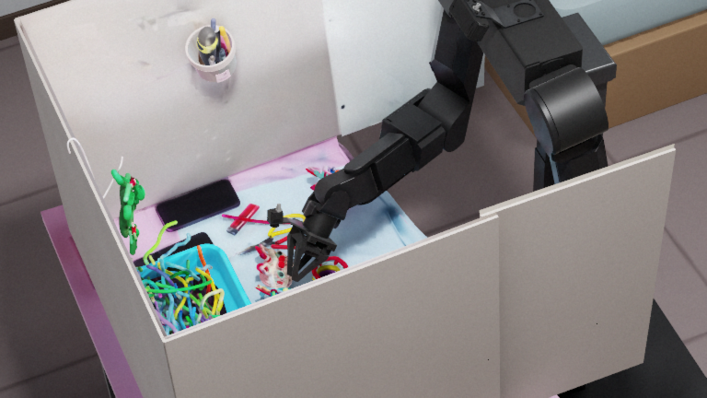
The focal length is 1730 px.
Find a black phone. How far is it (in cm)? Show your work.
Location: (198, 206)
Edges: (160, 219), (235, 191)
Size in the image = √((235 - 160)² + (219 - 191)²) = 80 px
True size ≈ 16.9 cm
Distance from the camera = focal length · true size / size in the image = 1730 · 16.9 / 80 = 365.5 cm
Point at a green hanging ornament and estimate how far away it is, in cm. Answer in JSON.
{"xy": [128, 203], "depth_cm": 303.4}
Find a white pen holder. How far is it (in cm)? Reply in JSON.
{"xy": [229, 65], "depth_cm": 331.2}
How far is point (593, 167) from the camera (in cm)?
302.8
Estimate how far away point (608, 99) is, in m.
4.656
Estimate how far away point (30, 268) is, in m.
4.512
